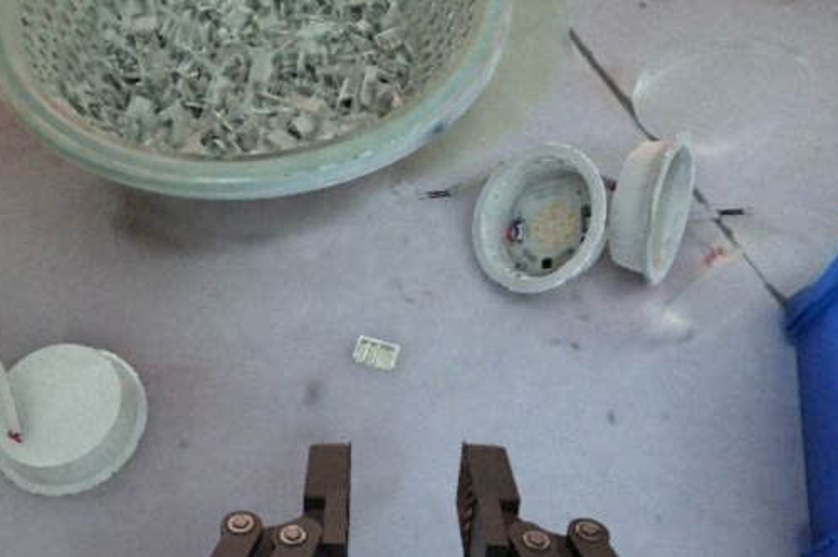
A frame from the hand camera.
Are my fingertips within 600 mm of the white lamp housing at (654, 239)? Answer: Yes
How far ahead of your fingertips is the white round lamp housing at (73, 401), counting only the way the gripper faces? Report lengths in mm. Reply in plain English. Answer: Close to 157 mm.
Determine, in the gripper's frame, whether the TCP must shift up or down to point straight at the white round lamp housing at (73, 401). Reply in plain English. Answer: Shift down.
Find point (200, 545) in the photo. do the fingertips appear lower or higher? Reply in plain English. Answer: The fingertips are higher in the photo.
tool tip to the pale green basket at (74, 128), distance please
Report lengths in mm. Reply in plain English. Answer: I'd put it at 241 mm.
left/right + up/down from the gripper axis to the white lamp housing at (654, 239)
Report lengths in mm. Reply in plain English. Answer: Move 141 mm right and 53 mm down.
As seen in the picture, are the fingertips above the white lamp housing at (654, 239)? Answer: No.
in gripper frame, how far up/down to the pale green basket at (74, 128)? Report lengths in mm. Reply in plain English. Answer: The gripper should go 15 mm up.
